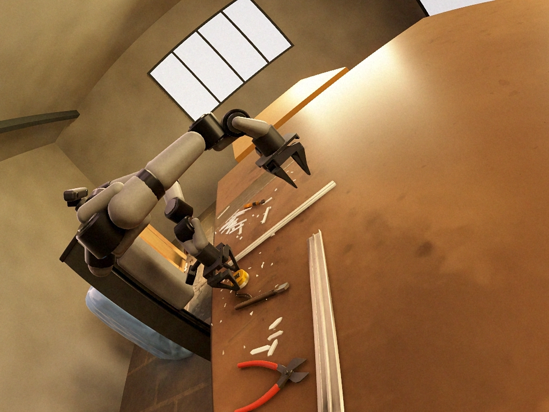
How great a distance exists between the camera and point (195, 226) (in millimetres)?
636

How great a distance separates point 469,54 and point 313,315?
1104mm

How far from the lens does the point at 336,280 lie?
0.488m

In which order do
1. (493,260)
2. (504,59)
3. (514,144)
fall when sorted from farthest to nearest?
(504,59) > (514,144) > (493,260)

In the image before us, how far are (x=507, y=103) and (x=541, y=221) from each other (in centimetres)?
38.1

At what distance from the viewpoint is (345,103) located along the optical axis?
1238mm

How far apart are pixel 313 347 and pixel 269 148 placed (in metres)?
0.394

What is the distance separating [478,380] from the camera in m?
0.192

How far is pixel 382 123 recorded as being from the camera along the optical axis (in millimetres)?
816

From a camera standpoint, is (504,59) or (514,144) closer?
(514,144)

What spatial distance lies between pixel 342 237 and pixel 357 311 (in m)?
0.197

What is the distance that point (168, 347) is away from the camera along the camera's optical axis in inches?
71.36

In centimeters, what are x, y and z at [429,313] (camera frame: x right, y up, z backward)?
(22.5, -15.5, -31.0)

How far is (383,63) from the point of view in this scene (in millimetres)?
1349

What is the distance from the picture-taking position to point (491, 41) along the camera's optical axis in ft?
2.124

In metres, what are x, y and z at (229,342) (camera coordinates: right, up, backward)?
(-0.106, -0.324, -0.555)

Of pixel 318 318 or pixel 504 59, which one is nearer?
pixel 318 318
